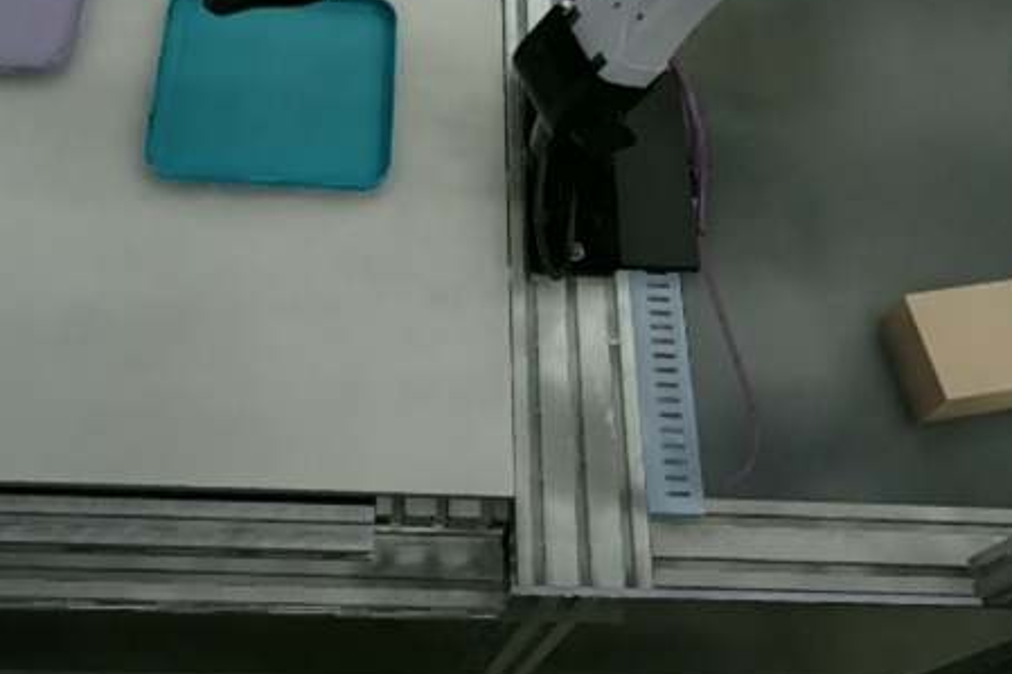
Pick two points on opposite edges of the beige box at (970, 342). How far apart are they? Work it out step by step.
True size ≈ 8.9 cm
Edge pixels: (961, 286), (982, 412)
Size in pixels = sqrt((982 - 961)^2 + (412 - 286)^2) = 128 px
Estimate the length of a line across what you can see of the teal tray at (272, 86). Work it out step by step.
True size ≈ 18.5 cm
Edge pixels: (155, 79), (394, 94)
Size in pixels = sqrt((394 - 155)^2 + (94 - 79)^2) = 239 px
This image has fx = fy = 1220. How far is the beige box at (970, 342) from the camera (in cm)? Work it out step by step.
Distance from the camera = focal length * true size / size in pixels = 1220 * 8.9 / 128 = 84.8 cm
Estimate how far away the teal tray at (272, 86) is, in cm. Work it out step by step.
Distance from the camera = focal length * true size / size in pixels = 1220 * 18.5 / 239 = 94.4 cm
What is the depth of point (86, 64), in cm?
95.0
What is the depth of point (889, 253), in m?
0.941
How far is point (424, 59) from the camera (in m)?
0.989
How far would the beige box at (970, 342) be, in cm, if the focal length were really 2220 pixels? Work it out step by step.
Distance from the camera = focal length * true size / size in pixels = 2220 * 8.9 / 128 = 154.4 cm
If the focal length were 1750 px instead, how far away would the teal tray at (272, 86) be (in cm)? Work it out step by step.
Distance from the camera = focal length * true size / size in pixels = 1750 * 18.5 / 239 = 135.5 cm
